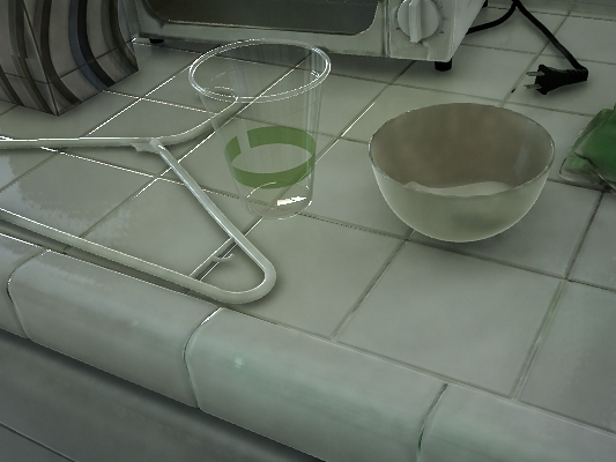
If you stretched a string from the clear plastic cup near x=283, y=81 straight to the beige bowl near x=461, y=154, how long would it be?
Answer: 14.5cm
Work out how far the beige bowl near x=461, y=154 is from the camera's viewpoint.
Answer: 56.9cm
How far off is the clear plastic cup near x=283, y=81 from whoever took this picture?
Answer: 56.4cm
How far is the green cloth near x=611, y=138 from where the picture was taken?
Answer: 57.6cm
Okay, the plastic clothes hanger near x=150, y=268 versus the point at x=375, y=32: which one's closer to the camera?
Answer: The plastic clothes hanger near x=150, y=268
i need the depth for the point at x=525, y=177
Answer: 53.5cm
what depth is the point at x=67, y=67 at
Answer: 72.7cm
